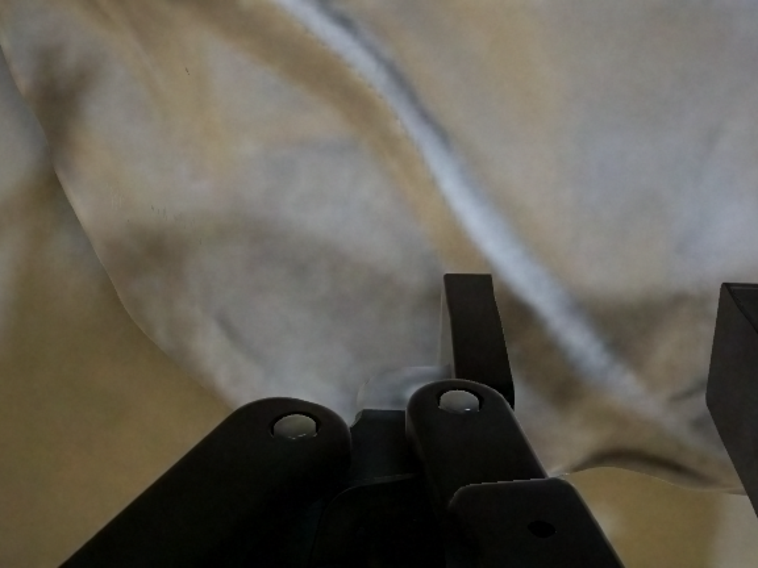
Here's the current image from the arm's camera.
How far ahead of your fingertips is the surface at (28, 128), counting only the way the gripper faces in centimeters? Roughly is fine. Answer: 9 cm
How far does the arm still need to advance before the fingertips are even with the surface at (176, 51) in centimeters? Roughly is fine. Answer: 4 cm
State the up/down offset of the surface at (176, 51) from the gripper's pointing line in the tool frame. Measure in centimeters. Roughly is fine. Answer: Up: 4 cm
